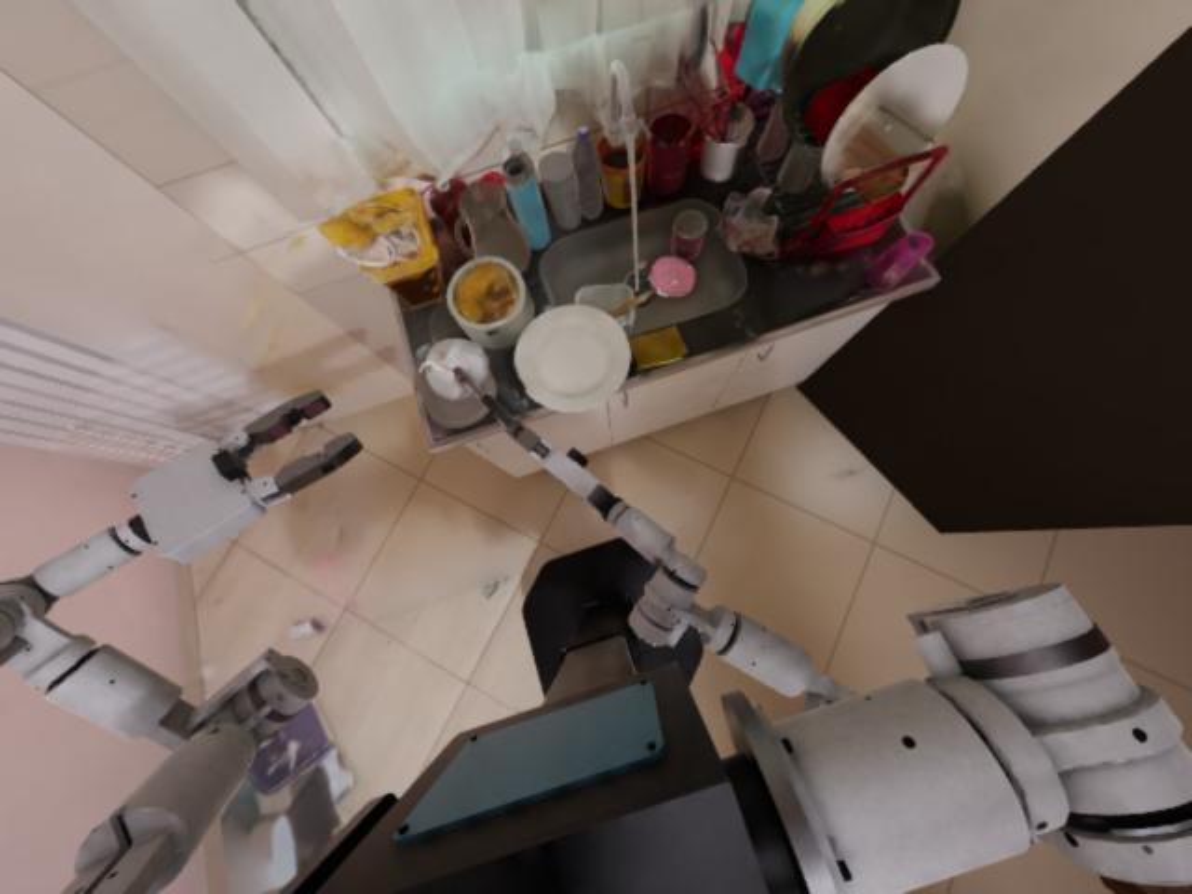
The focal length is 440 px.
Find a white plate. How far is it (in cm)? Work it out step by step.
Pixel: (576, 369)
Opposite edges: (521, 381), (625, 334)
Apparent size = sqrt((625 - 521)^2 + (381 - 334)^2) = 114 px
Actual size ≈ 24.9 cm
Distance = focal length * actual size / apparent size = 440 * 24.9 / 114 = 96.1 cm
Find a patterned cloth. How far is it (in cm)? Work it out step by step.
Pixel: (757, 233)
Opposite edges: (743, 251), (751, 192)
Apparent size = sqrt((751 - 743)^2 + (251 - 192)^2) = 60 px
Actual size ≈ 13.6 cm
Distance = focal length * actual size / apparent size = 440 * 13.6 / 60 = 99.7 cm
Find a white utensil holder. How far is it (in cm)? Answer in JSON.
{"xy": [721, 168], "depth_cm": 103.9}
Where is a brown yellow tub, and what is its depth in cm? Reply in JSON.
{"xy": [380, 250], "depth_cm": 92.7}
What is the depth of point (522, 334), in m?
0.985
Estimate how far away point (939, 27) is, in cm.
75.5
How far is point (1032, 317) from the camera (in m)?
0.902
